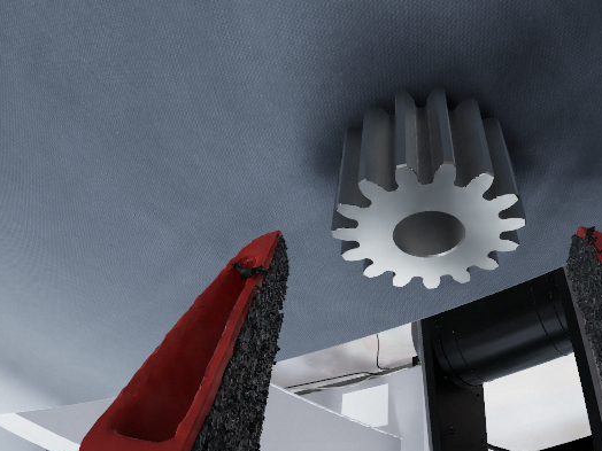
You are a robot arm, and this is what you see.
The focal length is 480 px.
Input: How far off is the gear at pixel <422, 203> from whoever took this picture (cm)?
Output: The camera is 9.2 cm from the gear at pixel <422, 203>.
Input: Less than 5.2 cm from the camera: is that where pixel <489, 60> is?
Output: no
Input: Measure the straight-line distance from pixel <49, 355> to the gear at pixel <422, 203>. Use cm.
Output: About 28.8 cm, straight-line.
